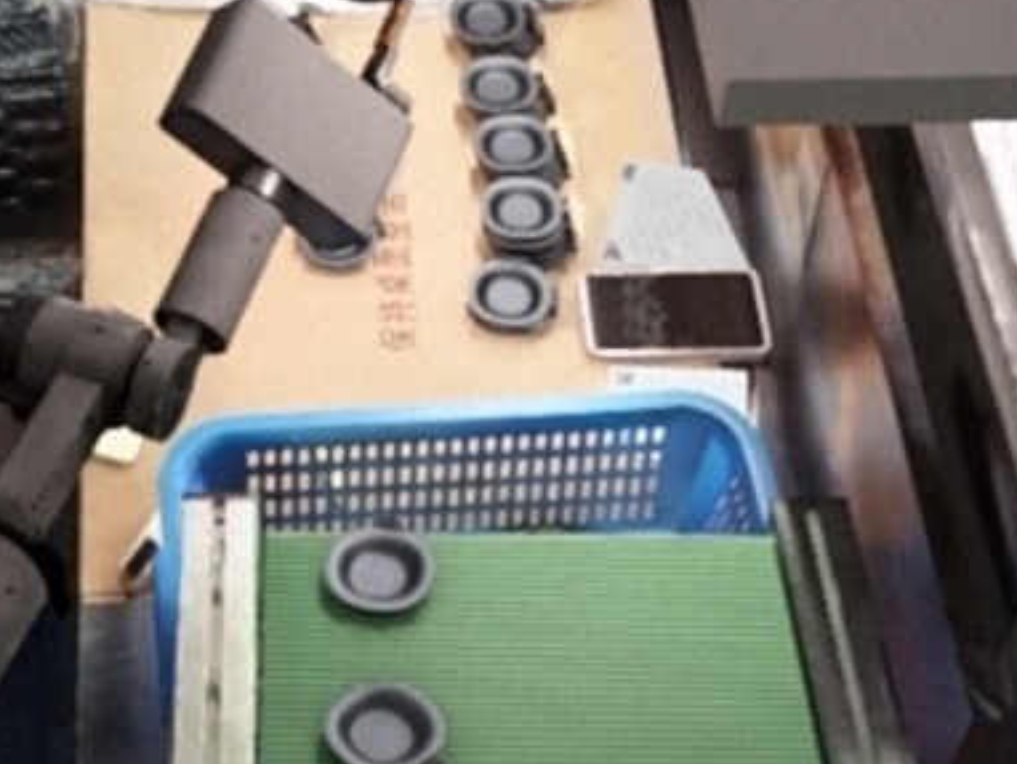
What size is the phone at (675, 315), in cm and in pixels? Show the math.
Physical size ≈ 13.4 cm
Edges: (583, 315), (763, 315)
Apparent size = 763 - 583 = 180 px
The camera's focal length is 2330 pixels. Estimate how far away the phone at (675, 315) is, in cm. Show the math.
Distance = focal length · physical size / apparent size = 2330 · 13.4 / 180 = 173.5 cm
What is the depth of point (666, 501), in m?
1.60
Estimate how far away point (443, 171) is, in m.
1.83
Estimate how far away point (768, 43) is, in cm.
100.9
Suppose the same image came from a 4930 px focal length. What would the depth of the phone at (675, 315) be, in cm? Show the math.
Distance = focal length · physical size / apparent size = 4930 · 13.4 / 180 = 367.0 cm
